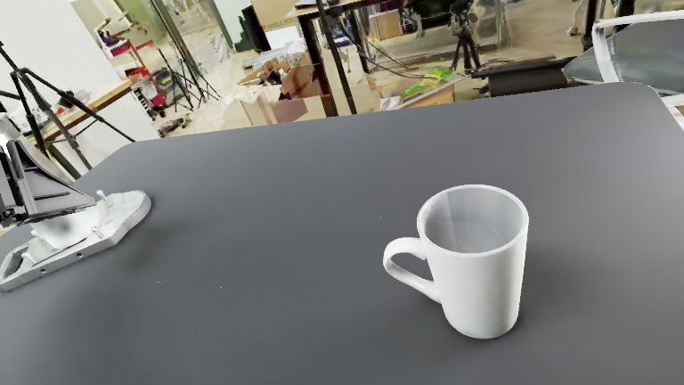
The estimated width of the white mug seen at x=456, y=241 is 11 cm.
Depth comparison of the base plate seen at x=42, y=253 and the white mug seen at x=456, y=241: the farther is the base plate.
